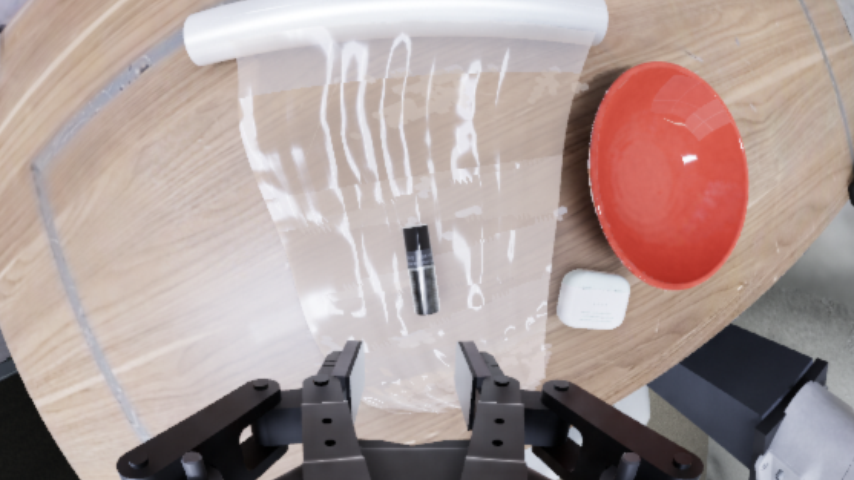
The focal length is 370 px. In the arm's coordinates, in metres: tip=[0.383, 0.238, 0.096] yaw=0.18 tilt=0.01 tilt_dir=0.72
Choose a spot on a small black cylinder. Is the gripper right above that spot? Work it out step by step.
Small black cylinder: pixel (427, 273)
Spot straight below the gripper: (407, 297)
Offset right in the picture ≈ 0.013 m
Offset up in the picture ≈ 0.021 m
Picture right, in the arm's axes = (cos(yaw), sin(yaw)) = (cos(0.18), sin(0.18)) = (0.984, 0.179)
Picture up, in the arm's axes = (-sin(yaw), cos(yaw)) = (-0.179, 0.984)
Move = offset right × picture right + offset up × picture up = 0.013 × (0.984, 0.179) + 0.021 × (-0.179, 0.984) = (0.009, 0.023) m
Target = tip + move = (0.383, 0.238) + (0.009, 0.023) = (0.392, 0.261) m
Distance to move = √(0.009² + 0.023²) = 0.025 m
Lined up (within 0.02 m)? 0.025 ≥ 0.02, so no
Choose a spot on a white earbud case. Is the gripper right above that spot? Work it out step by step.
White earbud case: pixel (591, 298)
Spot straight below the gripper: (407, 297)
Offset right in the picture ≈ 0.136 m
Offset up in the picture ≈ 0.001 m
Picture right, in the arm's axes = (cos(yaw), sin(yaw)) = (cos(0.18), sin(0.18)) = (0.984, 0.179)
Picture up, in the arm's axes = (-sin(yaw), cos(yaw)) = (-0.179, 0.984)
Move = offset right × picture right + offset up × picture up = 0.136 × (0.984, 0.179) + 0.001 × (-0.179, 0.984) = (0.134, 0.025) m
Target = tip + move = (0.383, 0.238) + (0.134, 0.025) = (0.517, 0.263) m
Distance to move = √(0.134² + 0.025²) = 0.136 m
Lined up (within 0.02 m)? 0.136 ≥ 0.02, so no
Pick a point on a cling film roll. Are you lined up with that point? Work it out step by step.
Cling film roll: pixel (203, 42)
Spot straight below the gripper: (407, 297)
Offset right in the picture ≈ -0.146 m
Offset up in the picture ≈ 0.188 m
Picture right, in the arm's axes = (cos(yaw), sin(yaw)) = (cos(0.18), sin(0.18)) = (0.984, 0.179)
Picture up, in the arm's axes = (-sin(yaw), cos(yaw)) = (-0.179, 0.984)
Move = offset right × picture right + offset up × picture up = -0.146 × (0.984, 0.179) + 0.188 × (-0.179, 0.984) = (-0.177, 0.159) m
Target = tip + move = (0.383, 0.238) + (-0.177, 0.159) = (0.206, 0.397) m
Distance to move = √((-0.177)² + 0.159²) = 0.238 m
Lined up (within 0.02 m)? 0.238 ≥ 0.02, so no
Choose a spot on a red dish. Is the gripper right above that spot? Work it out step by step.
Red dish: pixel (692, 195)
Spot straight below the gripper: (407, 297)
Offset right in the picture ≈ 0.244 m
Offset up in the picture ≈ 0.082 m
Picture right, in the arm's axes = (cos(yaw), sin(yaw)) = (cos(0.18), sin(0.18)) = (0.984, 0.179)
Picture up, in the arm's axes = (-sin(yaw), cos(yaw)) = (-0.179, 0.984)
Move = offset right × picture right + offset up × picture up = 0.244 × (0.984, 0.179) + 0.082 × (-0.179, 0.984) = (0.225, 0.124) m
Target = tip + move = (0.383, 0.238) + (0.225, 0.124) = (0.608, 0.362) m
Distance to move = √(0.225² + 0.124²) = 0.257 m
Lined up (within 0.02 m)? 0.257 ≥ 0.02, so no
